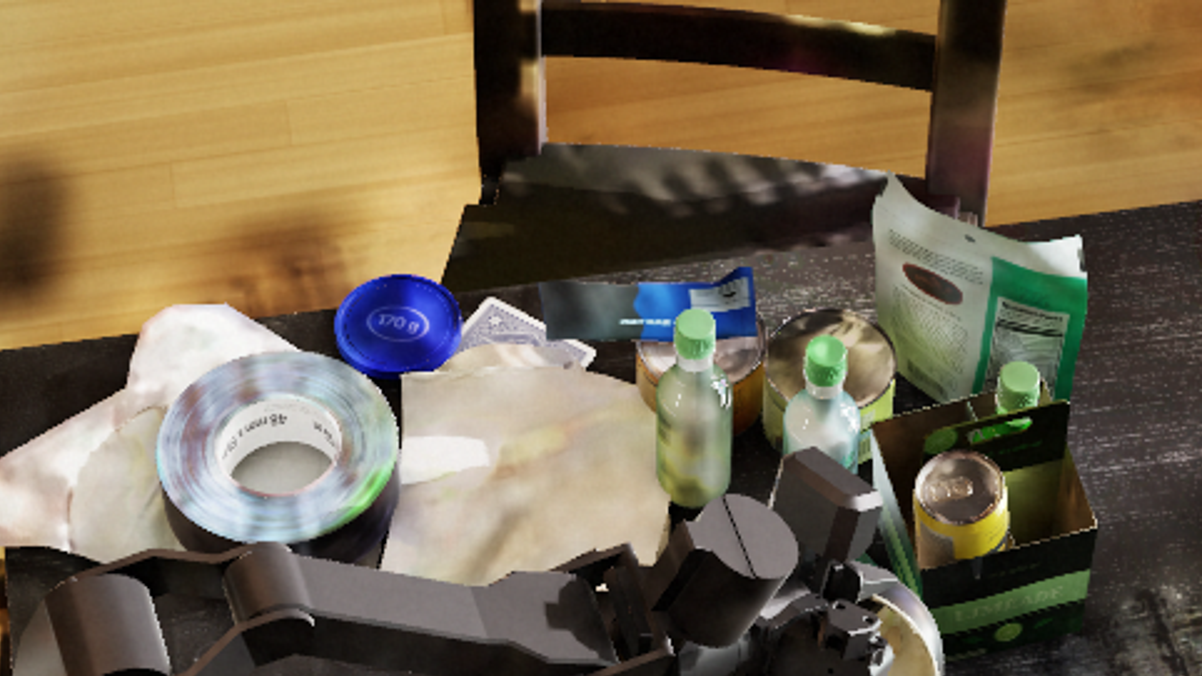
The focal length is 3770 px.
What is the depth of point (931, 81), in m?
2.893
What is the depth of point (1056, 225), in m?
2.571
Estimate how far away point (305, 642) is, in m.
1.887
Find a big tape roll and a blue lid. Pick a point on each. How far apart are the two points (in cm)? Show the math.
Big tape roll: at (360, 510), depth ≈ 237.2 cm
Blue lid: at (415, 313), depth ≈ 251.5 cm
Gap in the image plane ≈ 13.5 cm
Depth gap = 251.5 − 237.2 = 14.3 cm
Total distance = √(gap in the image plane² + depth gap²) = √(13.5² + 14.3²) = 19.7 cm
